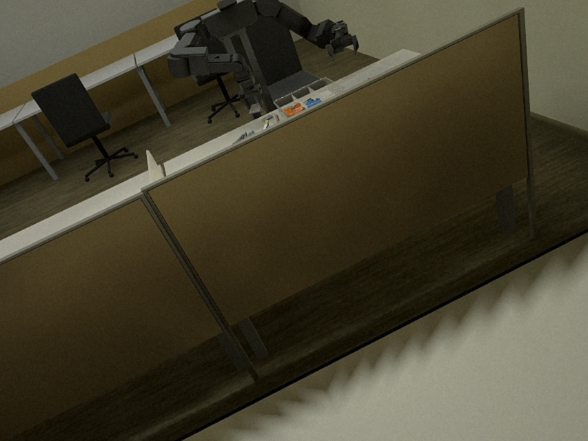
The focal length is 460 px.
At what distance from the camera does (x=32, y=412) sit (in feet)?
5.621

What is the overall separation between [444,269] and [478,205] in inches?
19.09

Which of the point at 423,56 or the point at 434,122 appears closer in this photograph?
the point at 423,56

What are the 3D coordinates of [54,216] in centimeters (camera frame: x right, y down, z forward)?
(-118.6, -2.2, 223.9)

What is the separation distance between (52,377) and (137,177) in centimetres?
100.8

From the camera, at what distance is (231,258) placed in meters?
1.689

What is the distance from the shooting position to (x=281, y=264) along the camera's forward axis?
1773mm

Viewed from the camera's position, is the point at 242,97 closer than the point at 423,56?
No

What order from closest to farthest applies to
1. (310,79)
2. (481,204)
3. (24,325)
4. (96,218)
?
(96,218)
(24,325)
(481,204)
(310,79)

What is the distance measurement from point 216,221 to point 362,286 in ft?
3.063

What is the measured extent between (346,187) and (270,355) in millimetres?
878

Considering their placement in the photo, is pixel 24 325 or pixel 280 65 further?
pixel 280 65

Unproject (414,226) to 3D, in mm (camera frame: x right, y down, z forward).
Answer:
(487, 24, 1898)

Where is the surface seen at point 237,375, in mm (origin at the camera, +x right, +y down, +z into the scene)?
(-253, 694, 2055)

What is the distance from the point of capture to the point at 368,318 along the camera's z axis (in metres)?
2.080

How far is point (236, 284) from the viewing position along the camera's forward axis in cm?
174.8

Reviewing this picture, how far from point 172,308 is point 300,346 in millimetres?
653

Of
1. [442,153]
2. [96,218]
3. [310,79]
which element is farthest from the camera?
[310,79]

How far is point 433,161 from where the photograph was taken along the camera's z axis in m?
1.777

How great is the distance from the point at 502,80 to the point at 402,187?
1.689ft

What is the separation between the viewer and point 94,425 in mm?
2089

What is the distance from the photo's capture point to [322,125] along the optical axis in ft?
5.122

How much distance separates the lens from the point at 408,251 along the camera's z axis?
233.3 cm
